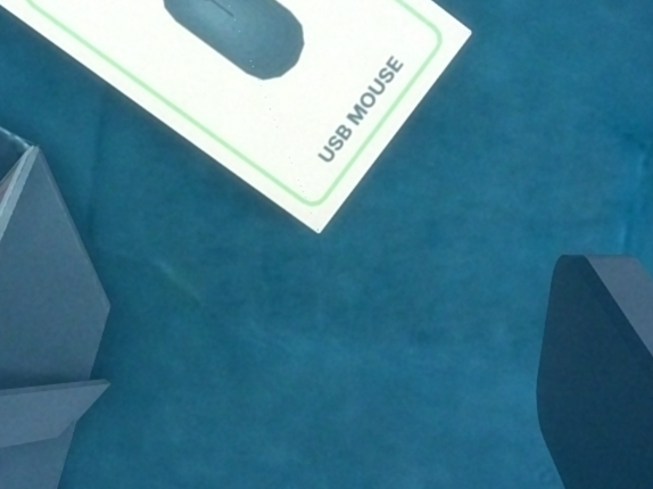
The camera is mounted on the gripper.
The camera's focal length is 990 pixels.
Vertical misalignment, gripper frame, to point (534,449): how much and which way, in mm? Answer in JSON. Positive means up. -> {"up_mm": -195}
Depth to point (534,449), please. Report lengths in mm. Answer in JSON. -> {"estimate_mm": 393}
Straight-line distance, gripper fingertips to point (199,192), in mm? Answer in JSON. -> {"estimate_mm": 258}
